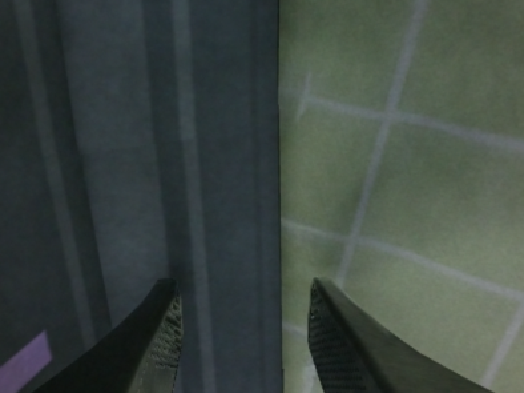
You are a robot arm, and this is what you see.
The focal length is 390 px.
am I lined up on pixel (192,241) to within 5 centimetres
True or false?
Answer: True
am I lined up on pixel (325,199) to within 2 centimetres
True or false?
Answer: False
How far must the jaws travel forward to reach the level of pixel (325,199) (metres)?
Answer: 0.013 metres in the pointing direction.
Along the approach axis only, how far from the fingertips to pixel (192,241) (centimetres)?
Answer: 0.9 centimetres ahead.
